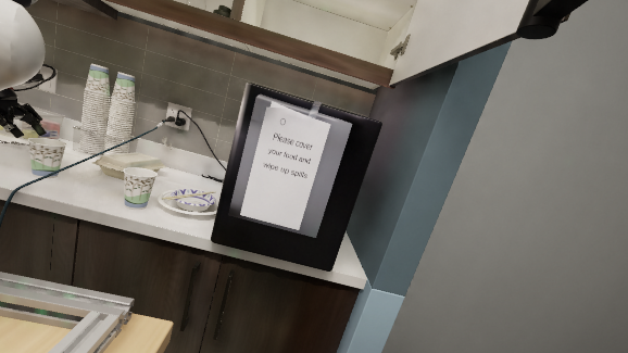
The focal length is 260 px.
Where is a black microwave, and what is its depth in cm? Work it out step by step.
Position in the image: (264, 205)
Opposite edges: (275, 258), (314, 102)
Size in pixels = √((314 - 275)² + (258 - 102)²) = 161 px
True size ≈ 43.7 cm
Distance = focal length · true size / size in pixels = 260 · 43.7 / 161 = 70.6 cm
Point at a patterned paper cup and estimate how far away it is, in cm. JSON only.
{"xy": [48, 154], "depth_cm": 80.0}
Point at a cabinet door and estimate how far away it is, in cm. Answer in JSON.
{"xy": [281, 340], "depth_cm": 83.8}
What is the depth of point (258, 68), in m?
1.216
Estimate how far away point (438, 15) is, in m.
0.675
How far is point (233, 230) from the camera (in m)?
0.710
